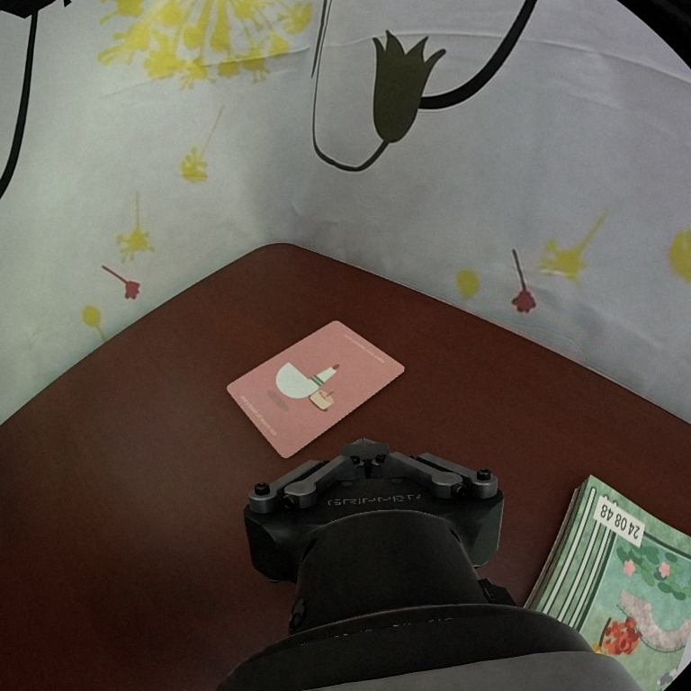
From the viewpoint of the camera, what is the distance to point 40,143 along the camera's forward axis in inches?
8.60

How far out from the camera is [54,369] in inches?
13.41

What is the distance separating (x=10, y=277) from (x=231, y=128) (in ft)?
1.05

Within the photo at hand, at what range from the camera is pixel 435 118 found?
0.860ft

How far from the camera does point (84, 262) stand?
325mm

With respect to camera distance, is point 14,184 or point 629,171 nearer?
point 629,171

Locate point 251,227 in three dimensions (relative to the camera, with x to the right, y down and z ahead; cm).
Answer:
(-13.8, -17.4, 49.0)

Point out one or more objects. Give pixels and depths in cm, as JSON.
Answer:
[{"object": "pink card", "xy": [304, 408], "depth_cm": 28.7}]

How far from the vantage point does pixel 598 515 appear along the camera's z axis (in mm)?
175

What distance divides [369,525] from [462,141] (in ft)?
0.99

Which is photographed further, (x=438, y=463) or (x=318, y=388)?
(x=318, y=388)

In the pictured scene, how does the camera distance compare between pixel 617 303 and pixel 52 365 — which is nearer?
pixel 617 303

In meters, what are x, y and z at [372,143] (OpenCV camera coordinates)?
(0.026, -0.201, 0.314)

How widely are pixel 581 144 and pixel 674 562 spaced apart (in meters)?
0.32

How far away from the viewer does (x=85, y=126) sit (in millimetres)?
246

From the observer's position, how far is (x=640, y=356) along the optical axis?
0.825 ft

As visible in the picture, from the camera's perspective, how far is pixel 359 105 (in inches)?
11.60

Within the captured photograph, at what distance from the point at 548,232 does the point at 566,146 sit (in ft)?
0.26
